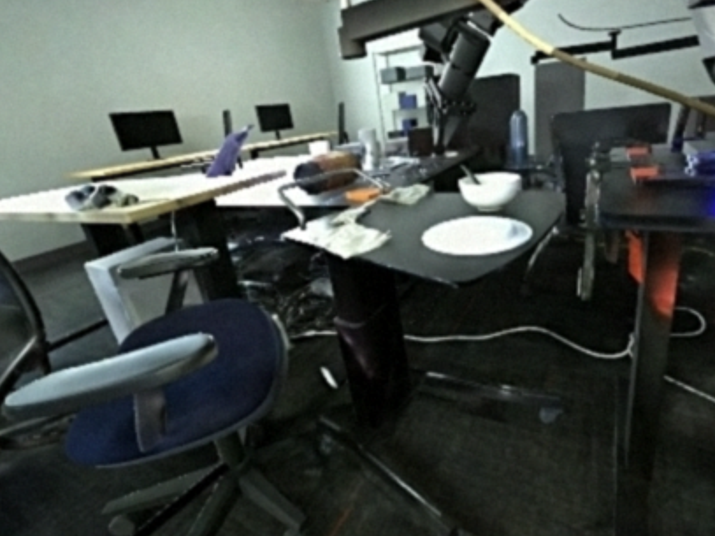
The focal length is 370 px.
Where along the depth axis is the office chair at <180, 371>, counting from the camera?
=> It's about 56.5 cm away.
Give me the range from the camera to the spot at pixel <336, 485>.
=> Maybe 105.4 cm.
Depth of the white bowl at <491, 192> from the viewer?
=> Depth: 68.9 cm.
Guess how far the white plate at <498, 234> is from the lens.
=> The camera is 57.1 cm from the white plate at <498, 234>.
